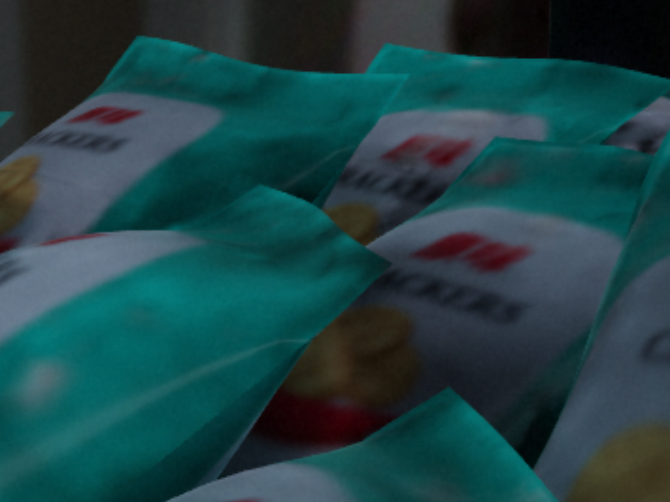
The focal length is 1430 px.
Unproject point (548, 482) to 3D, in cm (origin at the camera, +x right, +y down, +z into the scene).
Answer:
(2.6, 2.8, 17.2)

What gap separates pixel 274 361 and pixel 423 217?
116 millimetres

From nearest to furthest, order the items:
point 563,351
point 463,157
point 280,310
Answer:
point 280,310, point 563,351, point 463,157

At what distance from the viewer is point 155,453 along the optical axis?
0.164 meters

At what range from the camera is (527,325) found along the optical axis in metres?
0.224

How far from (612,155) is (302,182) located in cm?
6.1

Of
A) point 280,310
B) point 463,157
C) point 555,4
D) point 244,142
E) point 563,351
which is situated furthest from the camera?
point 555,4

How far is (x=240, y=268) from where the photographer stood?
7.16 inches

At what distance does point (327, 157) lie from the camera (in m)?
0.255

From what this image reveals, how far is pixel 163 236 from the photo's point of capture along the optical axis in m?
0.204

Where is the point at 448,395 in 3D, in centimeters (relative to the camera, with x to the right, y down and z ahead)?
(1.5, 1.8, 18.2)

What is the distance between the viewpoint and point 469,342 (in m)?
0.224

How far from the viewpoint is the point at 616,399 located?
172 mm

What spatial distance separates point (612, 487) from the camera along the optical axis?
0.532ft

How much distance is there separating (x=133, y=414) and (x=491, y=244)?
0.101m

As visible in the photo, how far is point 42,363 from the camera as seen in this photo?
0.170 meters

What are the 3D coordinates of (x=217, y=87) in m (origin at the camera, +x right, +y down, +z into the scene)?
(-0.024, -0.034, 0.298)

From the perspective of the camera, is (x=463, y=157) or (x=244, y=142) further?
(x=463, y=157)

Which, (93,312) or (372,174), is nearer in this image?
(93,312)

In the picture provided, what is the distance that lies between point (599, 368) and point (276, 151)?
0.096m

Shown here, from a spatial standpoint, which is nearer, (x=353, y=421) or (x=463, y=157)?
(x=353, y=421)

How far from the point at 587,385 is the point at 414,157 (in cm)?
14.1

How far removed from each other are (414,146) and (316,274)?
149 millimetres
